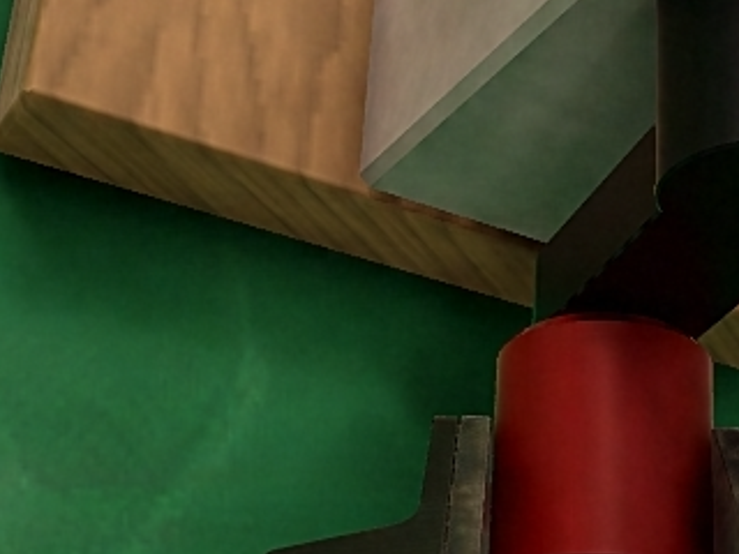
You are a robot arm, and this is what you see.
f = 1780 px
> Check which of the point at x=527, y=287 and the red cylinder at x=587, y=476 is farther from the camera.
The point at x=527, y=287
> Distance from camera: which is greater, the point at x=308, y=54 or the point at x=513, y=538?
The point at x=308, y=54
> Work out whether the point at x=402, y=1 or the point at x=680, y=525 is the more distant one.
The point at x=402, y=1
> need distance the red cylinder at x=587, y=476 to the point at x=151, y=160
Around 5.5 centimeters
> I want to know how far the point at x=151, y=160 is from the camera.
Around 17.6 centimeters
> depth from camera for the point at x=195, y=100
Around 17.4 centimeters
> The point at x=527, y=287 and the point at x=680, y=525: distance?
Around 5.0 centimeters
